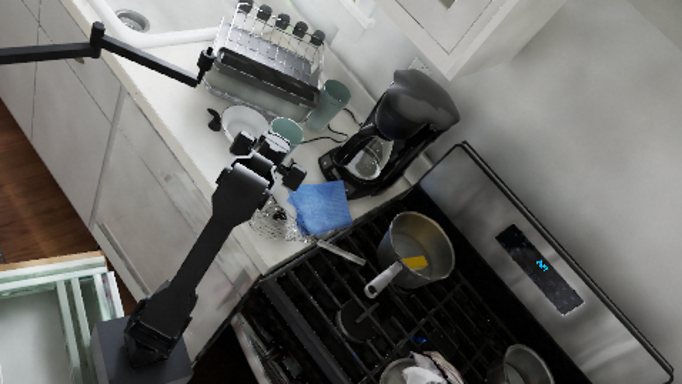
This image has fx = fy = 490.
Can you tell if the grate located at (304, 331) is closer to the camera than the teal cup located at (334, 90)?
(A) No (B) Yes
(B) Yes
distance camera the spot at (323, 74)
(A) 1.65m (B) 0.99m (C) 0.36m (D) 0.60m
(A) 1.65m
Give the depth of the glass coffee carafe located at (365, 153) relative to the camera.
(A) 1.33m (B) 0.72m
(A) 1.33m
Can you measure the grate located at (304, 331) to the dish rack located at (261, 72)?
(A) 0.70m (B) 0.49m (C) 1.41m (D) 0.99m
(A) 0.70m
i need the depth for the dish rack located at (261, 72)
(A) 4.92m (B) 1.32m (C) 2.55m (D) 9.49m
(B) 1.32m
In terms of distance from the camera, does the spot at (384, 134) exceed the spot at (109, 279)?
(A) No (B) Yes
(B) Yes
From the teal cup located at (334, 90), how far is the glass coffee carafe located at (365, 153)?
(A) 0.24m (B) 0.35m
(A) 0.24m
